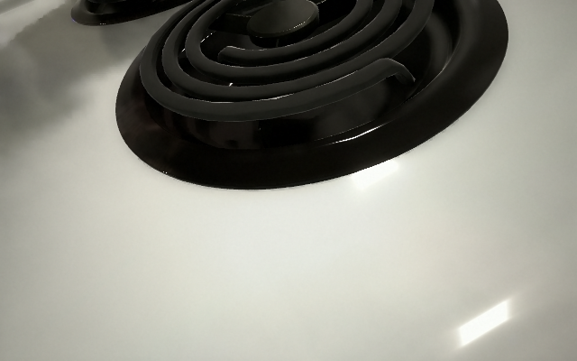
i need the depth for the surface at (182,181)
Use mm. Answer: 89
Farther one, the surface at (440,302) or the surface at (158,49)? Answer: surface at (158,49)
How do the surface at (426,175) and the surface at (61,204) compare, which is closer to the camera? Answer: surface at (426,175)
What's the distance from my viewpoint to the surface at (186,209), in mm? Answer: 82
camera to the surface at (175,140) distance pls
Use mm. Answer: 98
